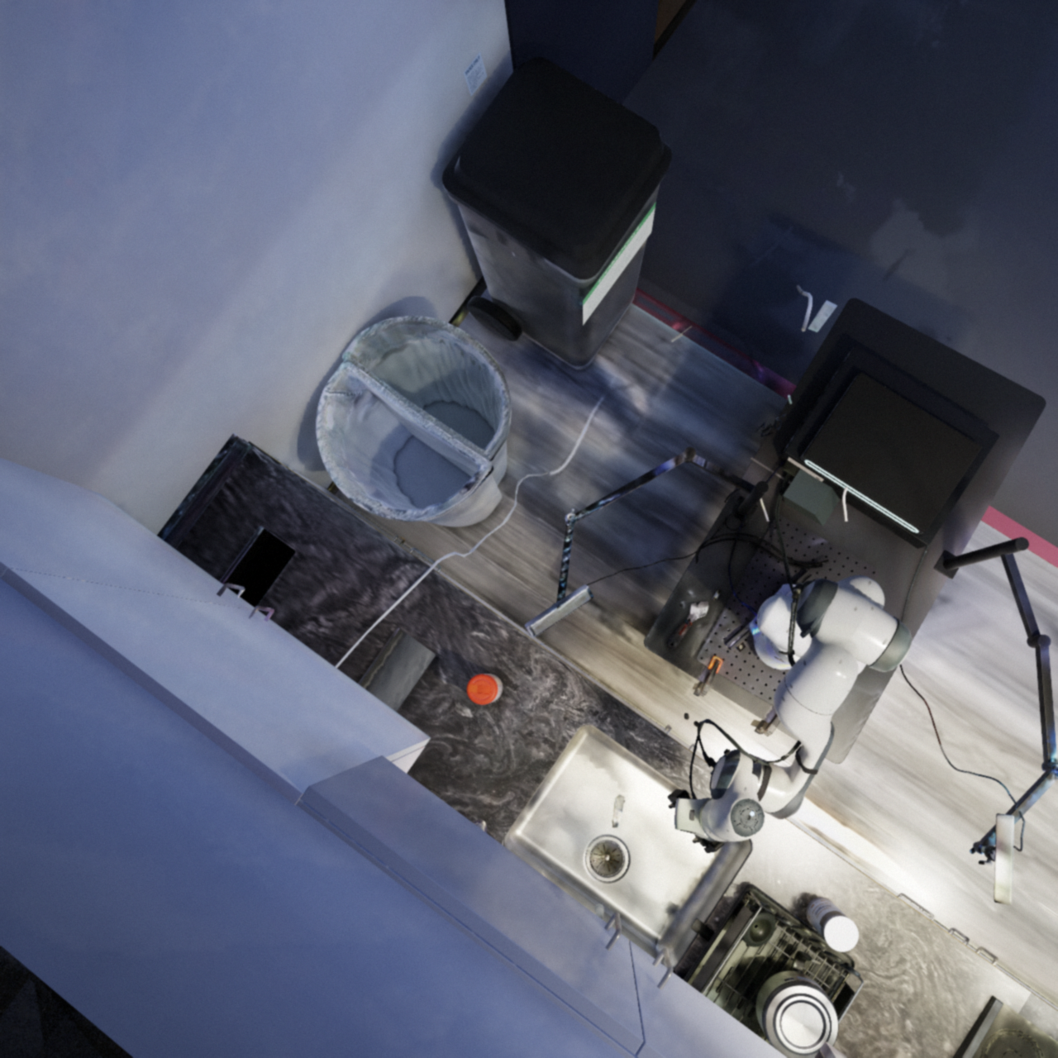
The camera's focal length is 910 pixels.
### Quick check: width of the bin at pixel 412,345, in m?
Roughly 0.27 m

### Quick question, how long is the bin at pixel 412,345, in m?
Roughly 0.52 m

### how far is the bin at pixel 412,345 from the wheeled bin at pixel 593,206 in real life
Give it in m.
Roughly 0.76 m

